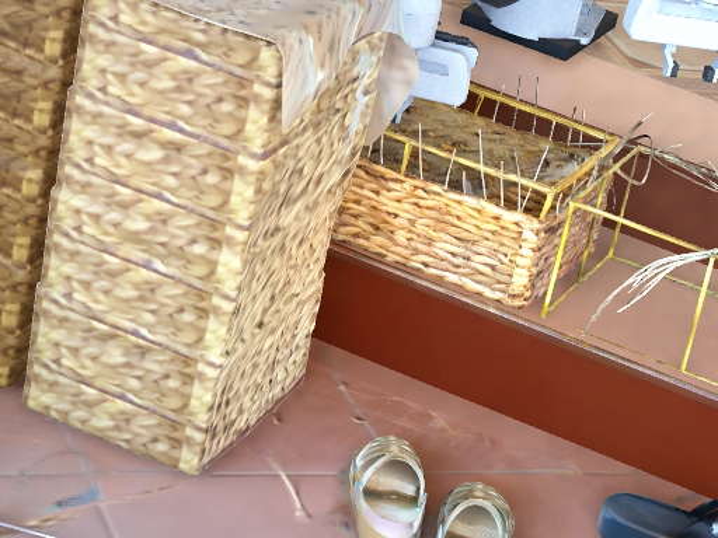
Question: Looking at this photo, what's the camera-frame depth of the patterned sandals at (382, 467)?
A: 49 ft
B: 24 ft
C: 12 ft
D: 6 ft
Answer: C

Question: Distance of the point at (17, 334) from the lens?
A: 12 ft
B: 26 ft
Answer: A

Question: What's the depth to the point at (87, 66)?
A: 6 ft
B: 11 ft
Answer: B

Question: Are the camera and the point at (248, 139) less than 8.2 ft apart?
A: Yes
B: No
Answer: B

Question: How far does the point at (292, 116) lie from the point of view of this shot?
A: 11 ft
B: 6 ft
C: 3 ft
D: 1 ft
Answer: A

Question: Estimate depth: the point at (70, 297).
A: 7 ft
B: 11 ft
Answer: B

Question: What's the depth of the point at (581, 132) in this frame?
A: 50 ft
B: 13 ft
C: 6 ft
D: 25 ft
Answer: B

